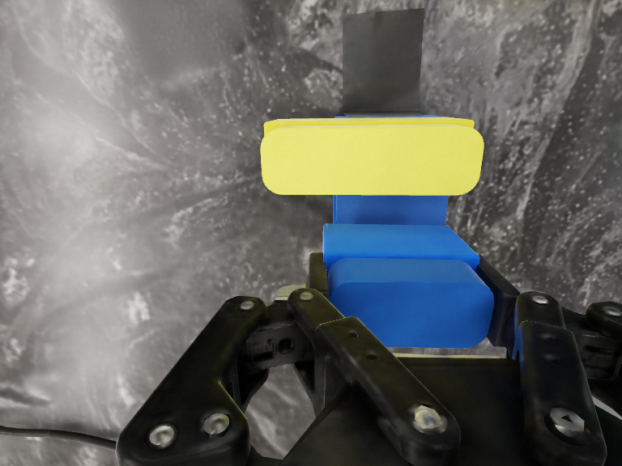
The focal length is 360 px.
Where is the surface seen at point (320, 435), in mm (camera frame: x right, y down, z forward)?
(2, 40, 71)

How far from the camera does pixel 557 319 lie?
105mm

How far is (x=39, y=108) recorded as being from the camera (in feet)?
0.813

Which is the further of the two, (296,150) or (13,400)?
(13,400)

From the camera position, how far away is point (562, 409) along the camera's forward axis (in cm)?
6.8

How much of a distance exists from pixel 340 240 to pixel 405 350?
17.5 centimetres

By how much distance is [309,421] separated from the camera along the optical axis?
0.326m

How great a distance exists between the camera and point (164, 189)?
26.1 centimetres

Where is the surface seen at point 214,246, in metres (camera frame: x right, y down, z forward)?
(-0.073, 0.010, 0.274)

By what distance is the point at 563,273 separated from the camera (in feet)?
0.865

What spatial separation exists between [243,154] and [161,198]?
7.0 centimetres

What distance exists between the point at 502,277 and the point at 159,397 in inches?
4.74

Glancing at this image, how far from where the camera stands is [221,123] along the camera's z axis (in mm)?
243

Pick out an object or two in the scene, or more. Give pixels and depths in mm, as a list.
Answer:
- black cable (108, 442): 335 mm

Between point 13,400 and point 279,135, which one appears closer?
point 279,135

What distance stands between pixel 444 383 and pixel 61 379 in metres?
0.367

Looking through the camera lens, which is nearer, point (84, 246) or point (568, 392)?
point (568, 392)

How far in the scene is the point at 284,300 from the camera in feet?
0.413
